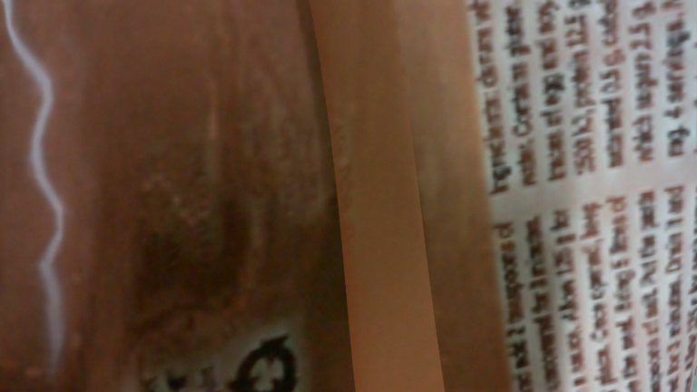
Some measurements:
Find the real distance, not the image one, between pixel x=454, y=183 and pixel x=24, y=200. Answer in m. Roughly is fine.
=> 0.04 m
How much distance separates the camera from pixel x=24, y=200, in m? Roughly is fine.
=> 0.06 m
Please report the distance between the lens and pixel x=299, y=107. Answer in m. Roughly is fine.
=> 0.07 m
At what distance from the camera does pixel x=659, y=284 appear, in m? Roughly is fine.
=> 0.09 m
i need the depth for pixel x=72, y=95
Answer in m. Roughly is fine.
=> 0.06 m
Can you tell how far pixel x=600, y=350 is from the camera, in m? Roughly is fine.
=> 0.09 m
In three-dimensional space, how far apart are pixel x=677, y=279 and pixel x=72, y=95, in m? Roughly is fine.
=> 0.06 m
